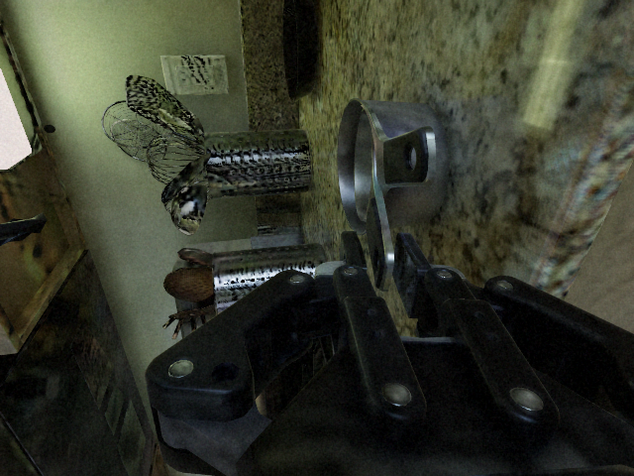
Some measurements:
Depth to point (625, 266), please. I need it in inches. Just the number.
7.6
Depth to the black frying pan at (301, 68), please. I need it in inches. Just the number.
20.0
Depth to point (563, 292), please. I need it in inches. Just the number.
6.6
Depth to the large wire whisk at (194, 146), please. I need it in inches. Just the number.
25.7
